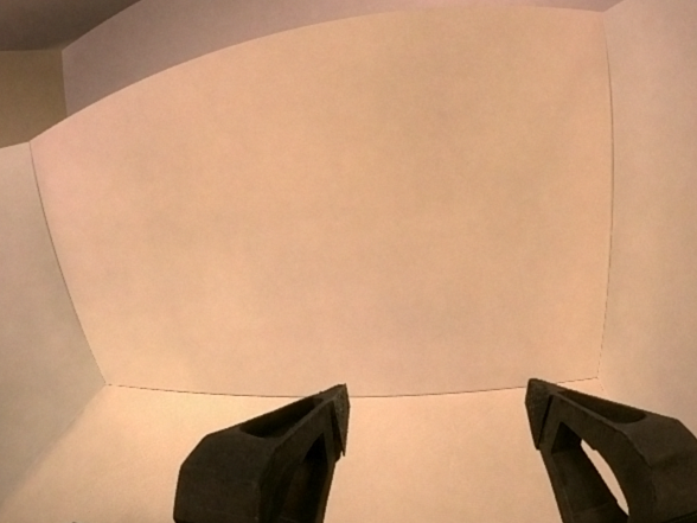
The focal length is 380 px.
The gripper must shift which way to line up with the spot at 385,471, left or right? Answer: left
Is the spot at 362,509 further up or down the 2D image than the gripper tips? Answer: down
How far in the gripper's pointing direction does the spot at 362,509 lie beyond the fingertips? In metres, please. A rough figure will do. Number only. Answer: 0.22
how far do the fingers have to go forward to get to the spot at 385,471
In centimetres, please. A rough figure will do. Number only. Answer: 29
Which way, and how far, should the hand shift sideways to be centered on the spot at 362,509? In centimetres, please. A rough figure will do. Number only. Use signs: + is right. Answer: -8
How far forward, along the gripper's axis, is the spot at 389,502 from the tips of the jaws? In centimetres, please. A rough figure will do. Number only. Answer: 23
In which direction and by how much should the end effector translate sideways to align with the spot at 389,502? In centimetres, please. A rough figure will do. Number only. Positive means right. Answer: -4
